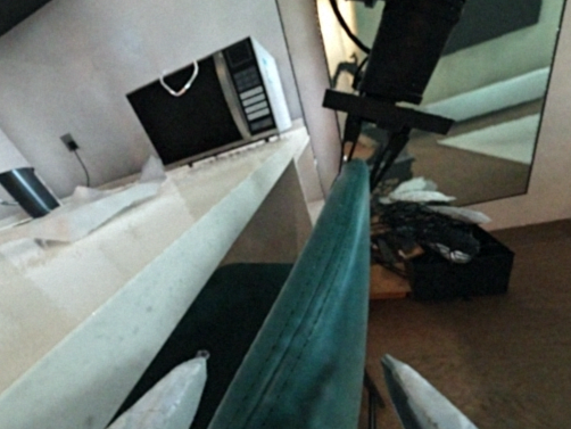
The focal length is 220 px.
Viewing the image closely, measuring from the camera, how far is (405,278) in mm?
890

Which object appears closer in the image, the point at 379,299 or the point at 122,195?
the point at 122,195

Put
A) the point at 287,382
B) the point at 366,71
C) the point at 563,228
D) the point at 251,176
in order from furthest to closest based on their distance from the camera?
the point at 563,228
the point at 251,176
the point at 366,71
the point at 287,382

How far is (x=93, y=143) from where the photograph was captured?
1326 mm

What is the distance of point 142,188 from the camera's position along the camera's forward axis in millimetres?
394

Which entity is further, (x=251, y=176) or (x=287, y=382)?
(x=251, y=176)

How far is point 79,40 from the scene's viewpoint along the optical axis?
3.657ft

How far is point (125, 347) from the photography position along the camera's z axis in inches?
3.88

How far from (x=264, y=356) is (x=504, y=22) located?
1.37 metres

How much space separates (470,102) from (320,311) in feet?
4.24

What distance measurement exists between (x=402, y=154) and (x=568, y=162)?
739 mm

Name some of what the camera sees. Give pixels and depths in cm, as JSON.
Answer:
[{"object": "microwave oven", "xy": [234, 115], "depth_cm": 74.4}, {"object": "white crumpled sheet", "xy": [76, 224], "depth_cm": 27.6}, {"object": "cardboard box", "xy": [386, 279], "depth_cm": 91.5}, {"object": "black crate", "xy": [444, 277], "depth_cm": 89.4}]

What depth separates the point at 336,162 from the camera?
1170mm

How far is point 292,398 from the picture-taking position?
70 mm

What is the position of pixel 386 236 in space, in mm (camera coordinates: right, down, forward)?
(531, 129, 1117)

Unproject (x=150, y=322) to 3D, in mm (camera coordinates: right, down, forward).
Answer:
(-73, 60, 113)

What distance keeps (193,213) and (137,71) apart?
130.7cm

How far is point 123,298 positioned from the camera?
0.341ft
